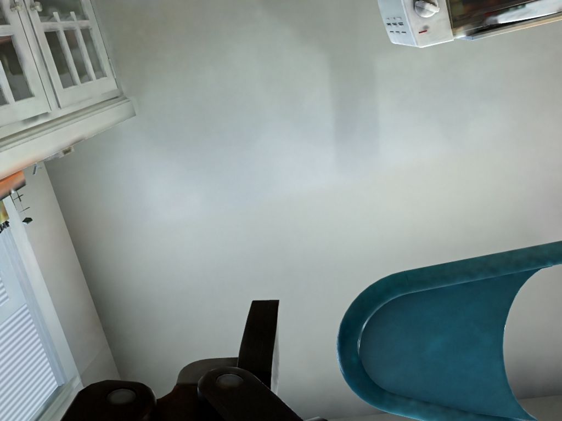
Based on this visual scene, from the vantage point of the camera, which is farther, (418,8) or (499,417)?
(418,8)

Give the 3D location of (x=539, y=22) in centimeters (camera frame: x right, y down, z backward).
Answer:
(39.4, -28.7, -95.6)

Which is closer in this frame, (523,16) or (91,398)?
(91,398)

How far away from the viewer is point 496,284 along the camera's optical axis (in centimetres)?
14.8

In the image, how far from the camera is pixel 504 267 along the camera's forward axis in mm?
145

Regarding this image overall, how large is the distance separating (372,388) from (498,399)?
33 mm

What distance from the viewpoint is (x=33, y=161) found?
176.1cm

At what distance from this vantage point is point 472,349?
152mm

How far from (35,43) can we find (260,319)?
78.48 inches

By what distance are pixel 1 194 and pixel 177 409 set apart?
1.726 meters

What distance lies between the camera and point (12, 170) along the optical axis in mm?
1663

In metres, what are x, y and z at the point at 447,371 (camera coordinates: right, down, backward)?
(0.041, 0.039, -0.153)

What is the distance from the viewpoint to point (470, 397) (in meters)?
0.155

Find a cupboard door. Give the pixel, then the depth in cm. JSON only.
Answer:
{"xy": [57, 94], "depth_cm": 198.1}

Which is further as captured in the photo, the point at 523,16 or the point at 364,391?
the point at 523,16

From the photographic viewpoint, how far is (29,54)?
6.144ft

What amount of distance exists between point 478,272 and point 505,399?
0.036 m

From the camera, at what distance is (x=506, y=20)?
3.153ft
